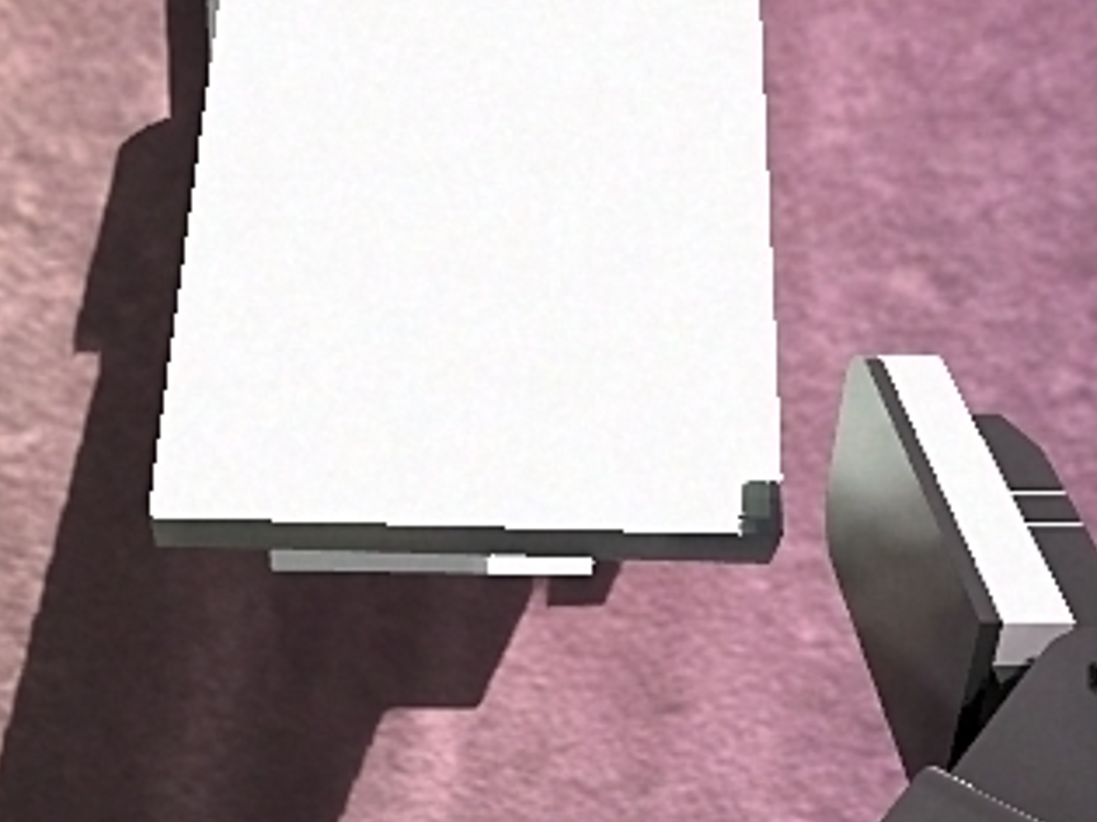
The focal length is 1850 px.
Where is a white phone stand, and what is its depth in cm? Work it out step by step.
Pixel: (440, 53)
Edges: (199, 165), (766, 167)
Apparent size = sqrt((766 - 199)^2 + (167 - 165)^2) = 567 px
True size ≈ 6.1 cm
Distance = focal length * true size / apparent size = 1850 * 6.1 / 567 = 19.9 cm
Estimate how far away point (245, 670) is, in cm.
31.1
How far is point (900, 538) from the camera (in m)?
0.148
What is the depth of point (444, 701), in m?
0.313
